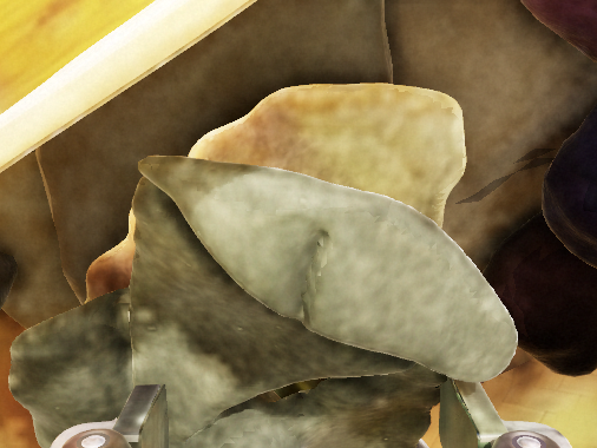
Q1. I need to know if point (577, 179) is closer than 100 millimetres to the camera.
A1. No

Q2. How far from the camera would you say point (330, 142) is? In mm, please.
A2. Around 188 millimetres.

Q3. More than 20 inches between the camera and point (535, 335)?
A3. No

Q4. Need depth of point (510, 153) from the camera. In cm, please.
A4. It's roughly 24.1 centimetres from the lens.

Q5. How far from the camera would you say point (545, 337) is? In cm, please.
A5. The depth is 29.4 centimetres.

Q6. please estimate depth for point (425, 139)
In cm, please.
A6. Depth: 18.6 centimetres.

